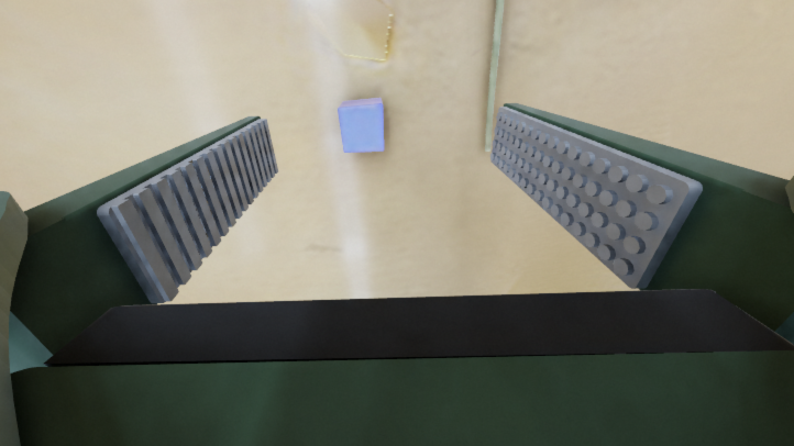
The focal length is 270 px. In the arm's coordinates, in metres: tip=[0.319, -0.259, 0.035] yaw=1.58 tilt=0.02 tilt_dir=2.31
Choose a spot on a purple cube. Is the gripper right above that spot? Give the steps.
Purple cube: at (366, 114)
Where the gripper would land: (377, 111)
Error right in the picture ≈ -0.007 m
Error up in the picture ≈ -0.002 m
Picture right, in the arm's axes = (cos(yaw), sin(yaw)) = (cos(1.58), sin(1.58)) = (-0.009, 1.000)
Picture up, in the arm's axes = (-sin(yaw), cos(yaw)) = (-1.000, -0.009)
Move = error right * picture right + error up * picture up = -0.007 * (-0.009, 1.000) + (-0.002) * (-1.000, -0.009) = (0.002, -0.007) m
Target = tip + move = (0.319, -0.259) + (0.002, -0.007) = (0.321, -0.266) m
Length of the move = sqrt(0.002^2 + (-0.007)^2) = 0.007 m
Lined up (within 0.02 m)? 0.007 < 0.02, so yes
